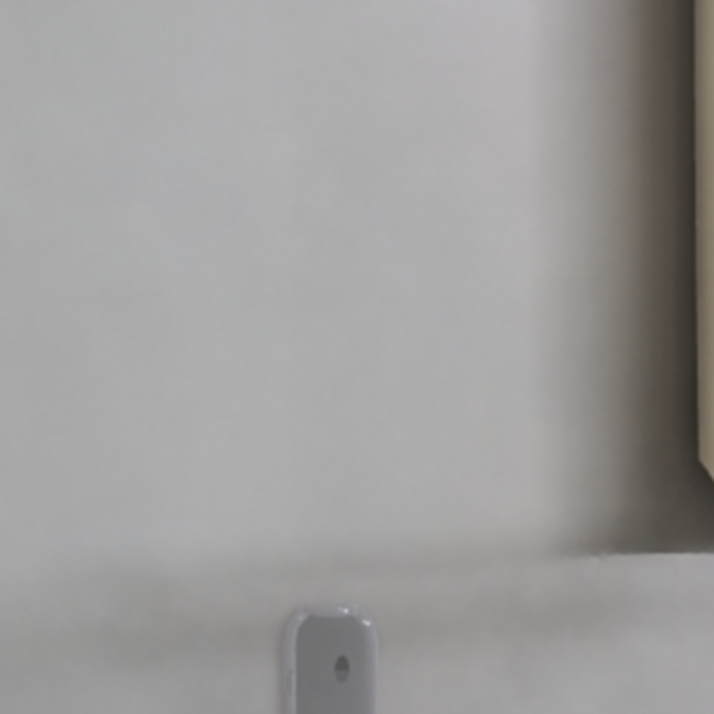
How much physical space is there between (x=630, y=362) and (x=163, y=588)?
2.43 inches

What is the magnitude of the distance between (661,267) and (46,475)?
0.249 ft

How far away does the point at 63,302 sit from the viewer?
0.527 feet

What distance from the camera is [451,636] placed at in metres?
0.166

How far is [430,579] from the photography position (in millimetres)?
165

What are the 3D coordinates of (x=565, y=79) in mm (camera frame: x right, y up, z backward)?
(23, 31, -156)

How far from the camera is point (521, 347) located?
16.1 centimetres

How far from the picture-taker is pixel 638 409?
6.36 inches

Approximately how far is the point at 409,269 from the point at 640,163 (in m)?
0.029

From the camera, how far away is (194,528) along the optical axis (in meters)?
0.164

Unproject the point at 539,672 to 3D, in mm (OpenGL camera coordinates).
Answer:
(22, -39, -166)

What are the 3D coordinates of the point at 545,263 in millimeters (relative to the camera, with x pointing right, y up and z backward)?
(22, 11, -159)

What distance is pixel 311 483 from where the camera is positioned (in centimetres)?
16.3

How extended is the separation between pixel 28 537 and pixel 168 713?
0.028 m

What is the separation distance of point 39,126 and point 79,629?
0.195 ft

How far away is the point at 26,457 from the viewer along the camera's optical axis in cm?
16.3

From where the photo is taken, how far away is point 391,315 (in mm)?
160

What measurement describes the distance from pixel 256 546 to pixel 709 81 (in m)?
0.074
